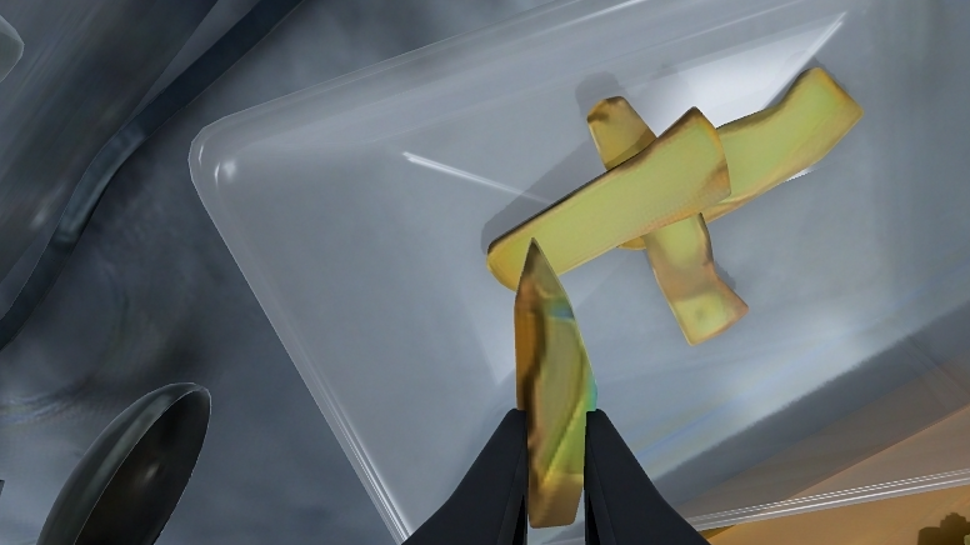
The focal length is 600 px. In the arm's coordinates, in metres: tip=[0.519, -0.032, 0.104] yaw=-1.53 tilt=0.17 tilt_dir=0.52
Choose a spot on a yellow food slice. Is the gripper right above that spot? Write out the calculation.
Yellow food slice: at (628, 199)
Spot straight below the gripper: (579, 265)
Offset right in the picture ≈ 0.014 m
Offset up in the picture ≈ 0.024 m
Picture right, in the arm's axes = (cos(yaw), sin(yaw)) = (cos(-1.53), sin(-1.53)) = (0.041, -0.999)
Picture up, in the arm's axes = (-sin(yaw), cos(yaw)) = (0.999, 0.041)
Move = offset right · picture right + offset up · picture up = 0.014 · (0.041, -0.999) + 0.024 · (0.999, 0.041) = (0.025, -0.013) m
New position = tip + move = (0.519, -0.032) + (0.025, -0.013) = (0.544, -0.045) m
Length of the move = √(0.025² + (-0.013)²) = 0.028 m
Lined up (within 0.02 m)? 0.028 ≥ 0.02, so no
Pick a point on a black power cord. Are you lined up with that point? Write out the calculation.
Black power cord: at (223, 56)
Spot straight below the gripper: (579, 265)
Offset right in the picture ≈ -0.100 m
Offset up in the picture ≈ 0.060 m
Picture right, in the arm's axes = (cos(yaw), sin(yaw)) = (cos(-1.53), sin(-1.53)) = (0.041, -0.999)
Picture up, in the arm's axes = (-sin(yaw), cos(yaw)) = (0.999, 0.041)
Move = offset right · picture right + offset up · picture up = -0.100 · (0.041, -0.999) + 0.060 · (0.999, 0.041) = (0.056, 0.102) m
New position = tip + move = (0.519, -0.032) + (0.056, 0.102) = (0.575, 0.070) m
Length of the move = √(0.056² + 0.102²) = 0.116 m
Lined up (within 0.02 m)? 0.116 ≥ 0.02, so no
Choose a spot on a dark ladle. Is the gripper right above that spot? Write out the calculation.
Dark ladle: at (164, 435)
Spot straight below the gripper: (579, 265)
Offset right in the picture ≈ -0.120 m
Offset up in the picture ≈ -0.039 m
Picture right, in the arm's axes = (cos(yaw), sin(yaw)) = (cos(-1.53), sin(-1.53)) = (0.041, -0.999)
Picture up, in the arm's axes = (-sin(yaw), cos(yaw)) = (0.999, 0.041)
Move = offset right · picture right + offset up · picture up = -0.120 · (0.041, -0.999) + (-0.039) · (0.999, 0.041) = (-0.044, 0.118) m
New position = tip + move = (0.519, -0.032) + (-0.044, 0.118) = (0.475, 0.086) m
Length of the move = √((-0.044)² + 0.118²) = 0.126 m
Lined up (within 0.02 m)? 0.126 ≥ 0.02, so no
